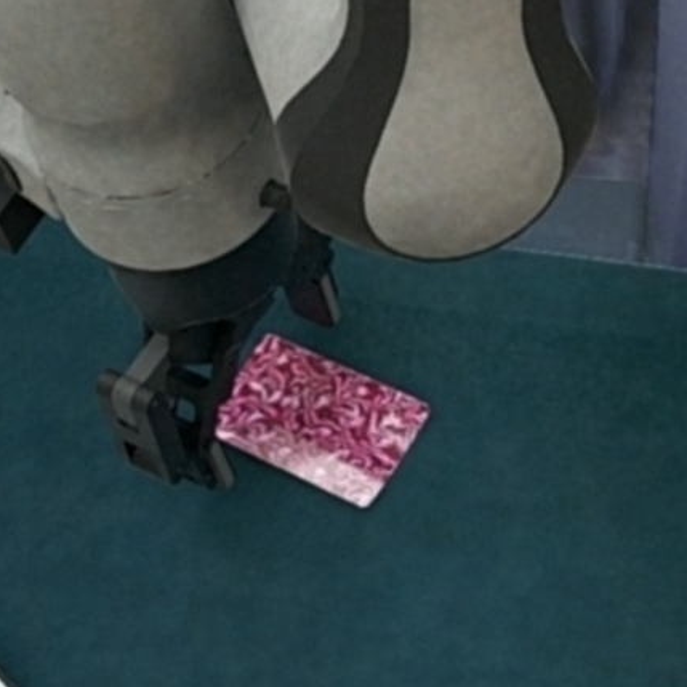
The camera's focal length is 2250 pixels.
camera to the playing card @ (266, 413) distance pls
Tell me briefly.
That's 98.5 cm.
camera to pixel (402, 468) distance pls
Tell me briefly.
That's 96.1 cm.
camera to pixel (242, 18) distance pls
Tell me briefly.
That's 72.8 cm.
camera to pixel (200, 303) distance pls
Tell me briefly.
That's 84.4 cm.
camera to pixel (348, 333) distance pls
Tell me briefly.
That's 100.1 cm.
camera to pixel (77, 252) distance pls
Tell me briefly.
That's 104.9 cm.
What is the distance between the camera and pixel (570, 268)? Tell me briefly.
99.9 cm.
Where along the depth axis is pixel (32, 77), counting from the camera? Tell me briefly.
Close to 72.7 cm.
